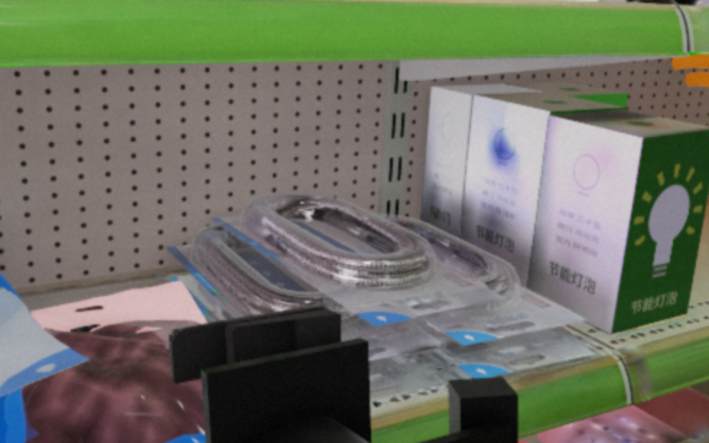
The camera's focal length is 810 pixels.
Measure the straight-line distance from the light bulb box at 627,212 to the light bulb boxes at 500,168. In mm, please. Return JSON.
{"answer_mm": 167}

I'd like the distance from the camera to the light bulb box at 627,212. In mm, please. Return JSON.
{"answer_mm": 693}

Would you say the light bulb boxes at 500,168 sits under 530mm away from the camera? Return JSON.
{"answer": false}

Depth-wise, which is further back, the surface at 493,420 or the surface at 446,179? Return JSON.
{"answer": "surface at 446,179"}

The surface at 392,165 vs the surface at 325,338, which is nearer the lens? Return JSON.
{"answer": "surface at 325,338"}

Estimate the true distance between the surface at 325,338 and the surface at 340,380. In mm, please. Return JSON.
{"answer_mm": 20}

